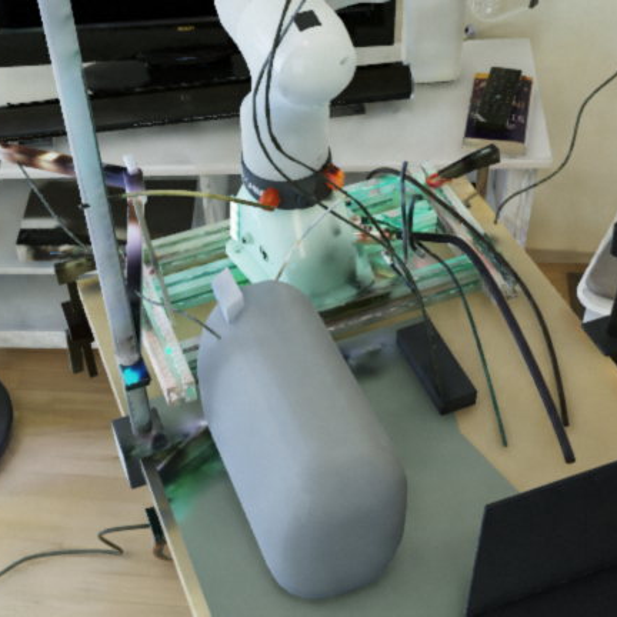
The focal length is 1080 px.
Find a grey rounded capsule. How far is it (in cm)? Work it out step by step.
Location: (304, 429)
Edge pixels: (235, 281), (364, 583)
Size in pixels = √((364 - 235)² + (583 - 281)²) = 328 px
Actual size ≈ 35.3 cm
Depth = focal length · actual size / size in pixels = 1080 · 35.3 / 328 = 116.2 cm
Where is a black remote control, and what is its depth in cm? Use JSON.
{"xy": [503, 100], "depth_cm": 186.7}
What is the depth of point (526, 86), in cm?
193.1
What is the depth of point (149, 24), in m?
2.024
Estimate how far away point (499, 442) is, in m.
1.305
